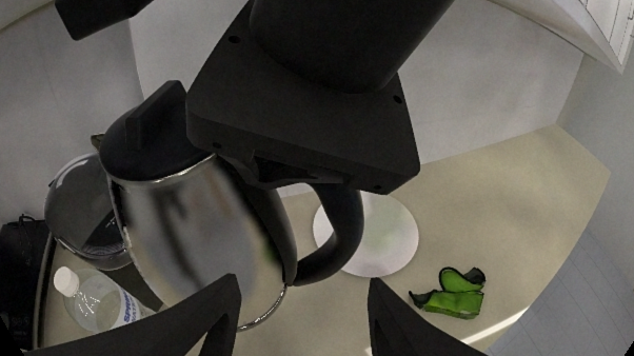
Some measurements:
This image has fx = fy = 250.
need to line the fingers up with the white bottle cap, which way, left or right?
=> Left for the white bottle cap.
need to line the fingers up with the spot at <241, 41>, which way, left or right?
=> Left for the spot at <241, 41>.
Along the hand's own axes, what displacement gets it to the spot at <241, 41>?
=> The TCP reaches the spot at <241, 41> after a tool-frame translation of 0.7 in left, 3.3 in up and 0.3 in forward.
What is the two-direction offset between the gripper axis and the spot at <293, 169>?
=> 0.3 in left and 1.1 in up, then it's aligned.
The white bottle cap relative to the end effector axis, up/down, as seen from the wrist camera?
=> Target offset 4.2 in down.
